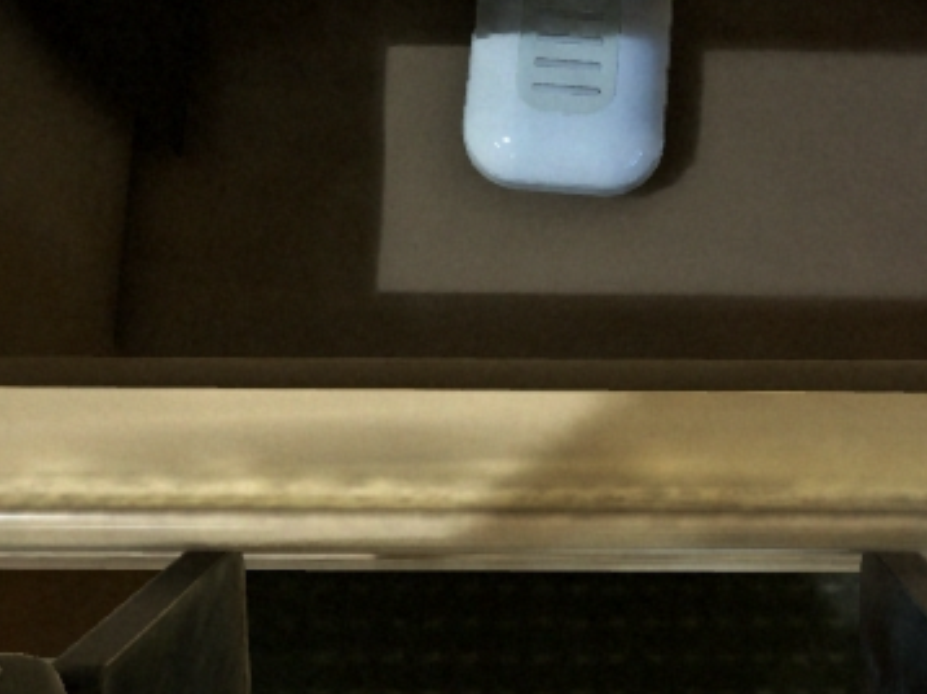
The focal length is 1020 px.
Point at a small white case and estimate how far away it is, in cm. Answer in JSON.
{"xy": [586, 104], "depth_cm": 22.0}
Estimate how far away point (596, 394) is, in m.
0.115
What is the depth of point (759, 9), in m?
0.250
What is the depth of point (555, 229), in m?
0.238
